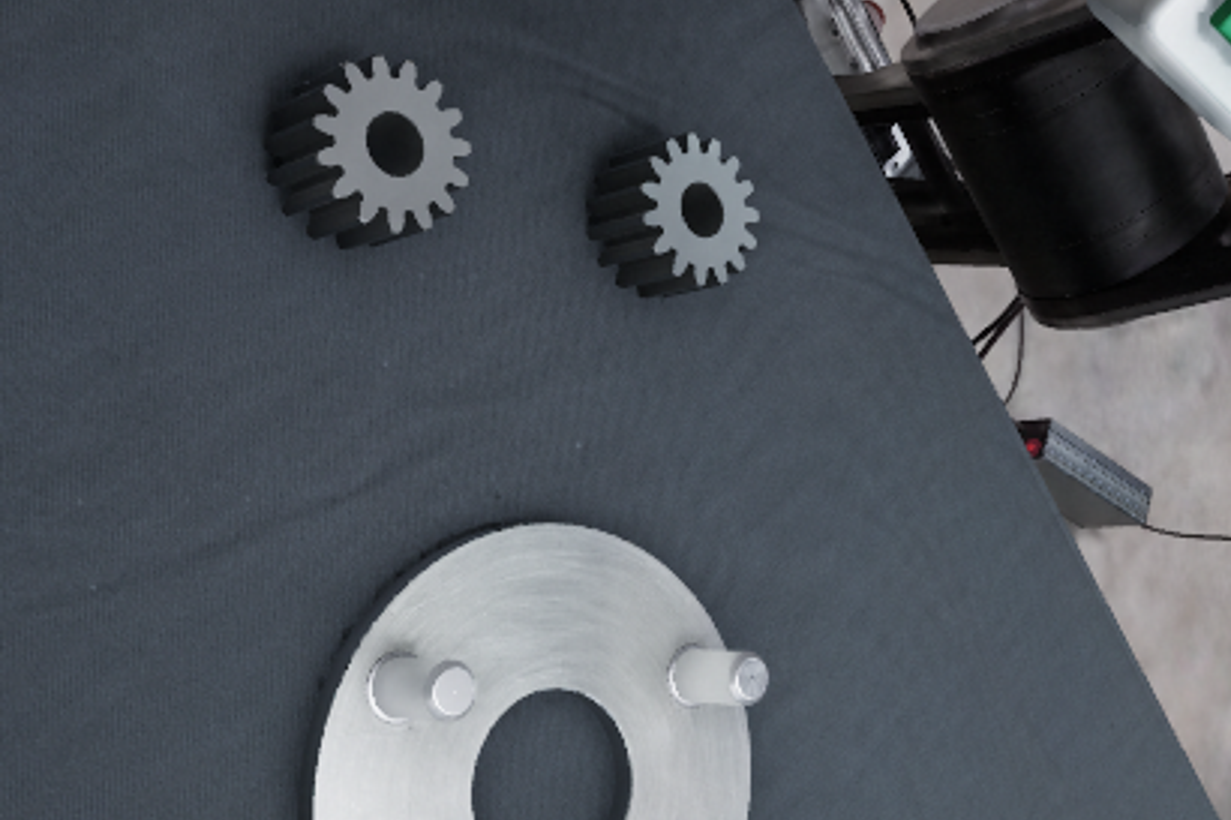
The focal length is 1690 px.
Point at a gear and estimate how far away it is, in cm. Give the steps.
Location: (692, 244)
Edge pixels: (595, 240), (746, 196)
Apparent span = sqrt((746 - 595)^2 + (240 - 196)^2) = 157 px
Physical span ≈ 4.4 cm
Distance from the camera = focal length * physical span / apparent span = 1690 * 4.4 / 157 = 47.4 cm
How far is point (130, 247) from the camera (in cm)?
38.0
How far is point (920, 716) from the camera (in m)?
0.548
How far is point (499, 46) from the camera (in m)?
0.451
